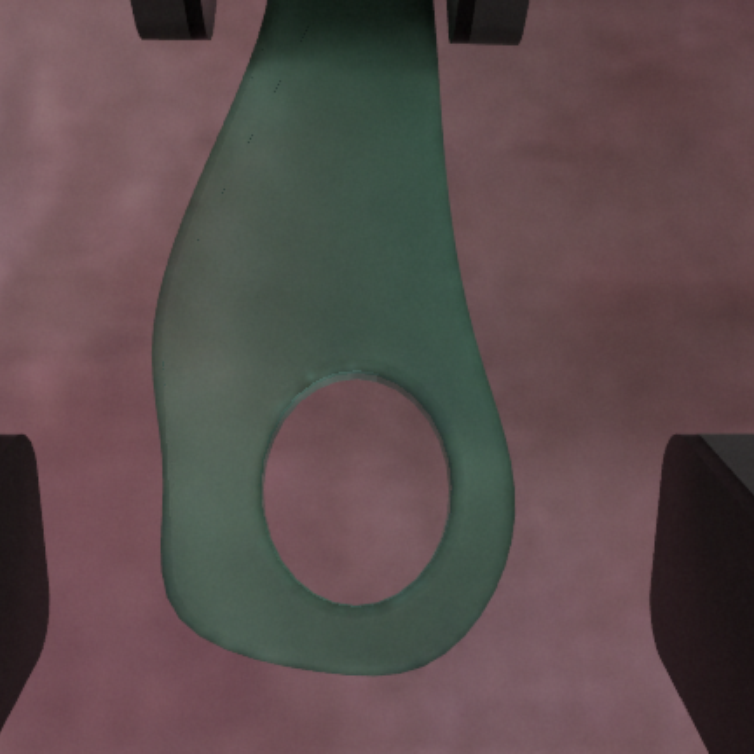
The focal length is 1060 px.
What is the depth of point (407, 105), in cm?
10.6
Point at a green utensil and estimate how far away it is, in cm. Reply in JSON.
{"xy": [355, 266], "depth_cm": 10.3}
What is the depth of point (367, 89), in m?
0.107
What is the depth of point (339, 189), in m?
0.105
